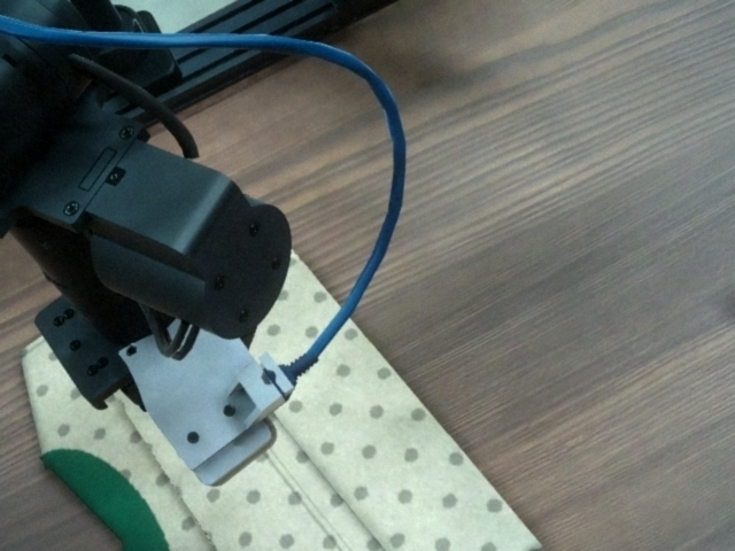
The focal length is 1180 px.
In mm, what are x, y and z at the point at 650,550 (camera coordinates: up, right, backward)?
(-145, 149, -621)

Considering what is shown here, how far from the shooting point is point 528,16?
0.84m

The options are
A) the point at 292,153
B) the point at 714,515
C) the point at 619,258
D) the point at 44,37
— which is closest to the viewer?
the point at 44,37

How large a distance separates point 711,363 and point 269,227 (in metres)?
0.32

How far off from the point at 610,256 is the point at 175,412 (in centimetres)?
30.8

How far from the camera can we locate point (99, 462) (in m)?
0.73

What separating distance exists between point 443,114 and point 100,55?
25.2cm

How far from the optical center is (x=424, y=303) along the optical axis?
735 millimetres

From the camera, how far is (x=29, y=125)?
43.5cm

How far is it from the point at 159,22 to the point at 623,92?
1.40 meters

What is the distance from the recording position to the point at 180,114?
0.87 metres

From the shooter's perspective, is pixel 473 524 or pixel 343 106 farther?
pixel 343 106

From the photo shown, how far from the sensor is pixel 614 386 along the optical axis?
674 mm

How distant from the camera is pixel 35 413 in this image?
2.476 ft

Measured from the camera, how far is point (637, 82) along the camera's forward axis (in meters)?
0.78

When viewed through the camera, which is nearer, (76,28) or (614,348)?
(76,28)

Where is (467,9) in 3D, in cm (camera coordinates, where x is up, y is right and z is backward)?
(19.3, 7.3, -85.5)

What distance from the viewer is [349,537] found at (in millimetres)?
647

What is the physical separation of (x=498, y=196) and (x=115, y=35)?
0.39 meters

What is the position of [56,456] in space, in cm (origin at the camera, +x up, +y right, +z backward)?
(-11.3, -19.4, -73.5)

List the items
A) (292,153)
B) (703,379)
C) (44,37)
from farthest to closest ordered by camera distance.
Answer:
1. (292,153)
2. (703,379)
3. (44,37)

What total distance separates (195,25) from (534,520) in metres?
0.47
